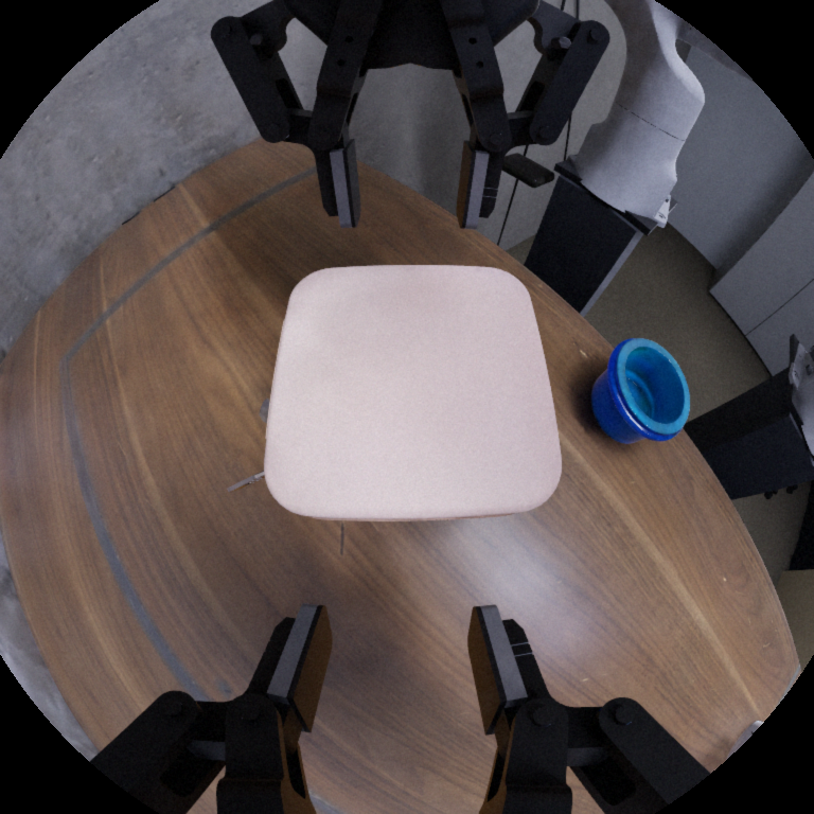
how much further forward from fingertips to the pink square box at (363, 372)
(in cm) Leave out the unit.
Answer:
3.7
Should the arm shift up or down, in the image from its camera, to be aimed at the pink square box?
Answer:
up
The blue bowl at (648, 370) within 19 cm of the fingers' ends?
Answer:
nope
